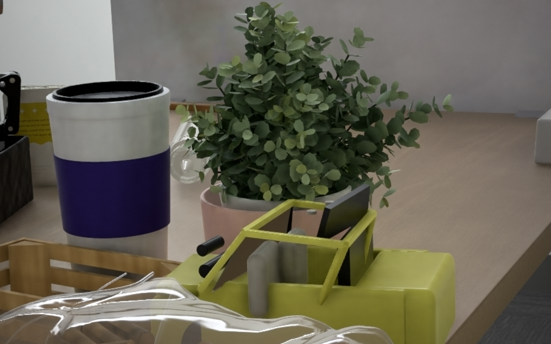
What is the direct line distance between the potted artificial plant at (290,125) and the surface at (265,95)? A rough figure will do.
~3 centimeters
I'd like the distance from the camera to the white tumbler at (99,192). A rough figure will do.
~101 centimeters
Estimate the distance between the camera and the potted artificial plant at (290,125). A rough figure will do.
~99 centimeters
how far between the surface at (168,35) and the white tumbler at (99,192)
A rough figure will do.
~95 centimeters
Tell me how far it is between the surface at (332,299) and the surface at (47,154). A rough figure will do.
~67 centimeters
